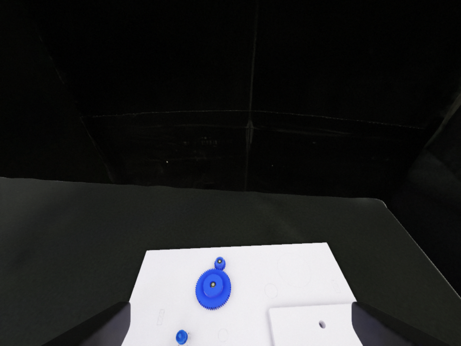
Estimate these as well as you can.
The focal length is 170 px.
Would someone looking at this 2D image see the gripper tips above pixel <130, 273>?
no

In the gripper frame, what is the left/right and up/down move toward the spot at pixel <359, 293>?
225 mm right, 152 mm down

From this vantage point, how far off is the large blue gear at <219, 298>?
287 mm

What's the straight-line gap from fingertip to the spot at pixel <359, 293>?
364 mm

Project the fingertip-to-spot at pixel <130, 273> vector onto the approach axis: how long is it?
270 mm

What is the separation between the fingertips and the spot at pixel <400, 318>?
388 mm

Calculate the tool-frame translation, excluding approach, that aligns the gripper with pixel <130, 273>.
198 mm left, 132 mm down

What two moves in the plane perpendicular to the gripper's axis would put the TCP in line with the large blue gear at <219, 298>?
23 mm left, 147 mm down

